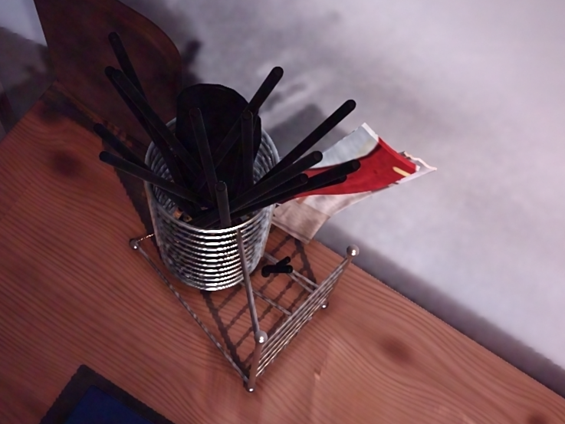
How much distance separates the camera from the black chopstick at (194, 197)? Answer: Approx. 620 millimetres.
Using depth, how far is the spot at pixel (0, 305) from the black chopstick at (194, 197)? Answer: Approx. 192 millimetres.
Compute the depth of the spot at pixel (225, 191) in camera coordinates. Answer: Approx. 501 millimetres.
